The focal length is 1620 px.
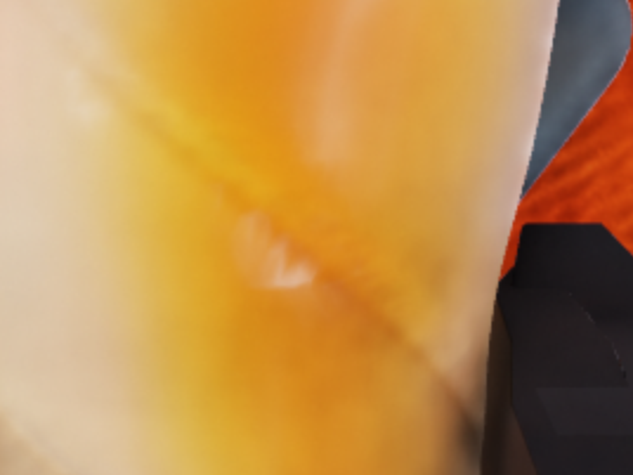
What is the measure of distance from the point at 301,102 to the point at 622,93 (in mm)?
61

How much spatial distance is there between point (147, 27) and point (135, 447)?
0.022 metres

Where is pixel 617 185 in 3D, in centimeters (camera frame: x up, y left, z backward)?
(0.4, -2.4, -13.3)

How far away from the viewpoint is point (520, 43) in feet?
0.258

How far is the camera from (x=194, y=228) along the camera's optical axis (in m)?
0.076

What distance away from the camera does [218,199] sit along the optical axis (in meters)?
0.076

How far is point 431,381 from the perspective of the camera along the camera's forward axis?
0.085 meters

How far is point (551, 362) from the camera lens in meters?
0.087

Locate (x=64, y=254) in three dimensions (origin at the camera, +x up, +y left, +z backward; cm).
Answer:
(-0.1, 1.2, -7.7)

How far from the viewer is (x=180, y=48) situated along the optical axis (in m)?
0.073

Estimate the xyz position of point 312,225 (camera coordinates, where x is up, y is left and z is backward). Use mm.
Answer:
(1, 0, -77)

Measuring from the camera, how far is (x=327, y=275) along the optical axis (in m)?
0.078

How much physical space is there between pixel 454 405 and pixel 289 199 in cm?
1.8

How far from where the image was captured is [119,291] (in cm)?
7.7

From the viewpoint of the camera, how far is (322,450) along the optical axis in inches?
3.24
